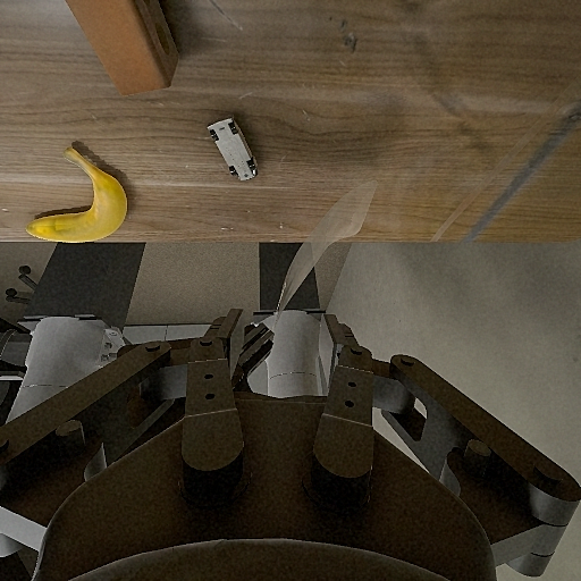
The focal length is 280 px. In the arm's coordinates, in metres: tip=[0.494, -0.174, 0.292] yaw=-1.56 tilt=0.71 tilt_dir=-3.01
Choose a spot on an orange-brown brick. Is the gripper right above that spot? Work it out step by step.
Orange-brown brick: at (151, 64)
Spot straight below the gripper: (269, 103)
Offset right in the picture ≈ -0.085 m
Offset up in the picture ≈ 0.050 m
Picture right, in the arm's axes = (cos(yaw), sin(yaw)) = (cos(-1.56), sin(-1.56)) = (0.011, -1.000)
Picture up, in the arm's axes = (-sin(yaw), cos(yaw)) = (1.000, 0.011)
Move = offset right · picture right + offset up · picture up = -0.085 · (0.011, -1.000) + 0.050 · (1.000, 0.011) = (0.049, 0.086) m
Target = tip + move = (0.494, -0.174) + (0.049, 0.086) = (0.543, -0.088) m
Distance to move = √(0.049² + 0.086²) = 0.099 m
Lined up (within 0.02 m)? 0.099 ≥ 0.02, so no
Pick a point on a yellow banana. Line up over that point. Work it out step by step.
Yellow banana: at (107, 219)
Spot straight below the gripper: (269, 103)
Offset right in the picture ≈ -0.198 m
Offset up in the picture ≈ -0.119 m
Picture right, in the arm's axes = (cos(yaw), sin(yaw)) = (cos(-1.56), sin(-1.56)) = (0.011, -1.000)
Picture up, in the arm's axes = (-sin(yaw), cos(yaw)) = (1.000, 0.011)
Move = offset right · picture right + offset up · picture up = -0.198 · (0.011, -1.000) + (-0.119) · (1.000, 0.011) = (-0.121, 0.197) m
Target = tip + move = (0.494, -0.174) + (-0.121, 0.197) = (0.373, 0.023) m
Distance to move = √((-0.121)² + 0.197²) = 0.231 m
Lined up already (within 0.02 m)? 0.231 ≥ 0.02, so no
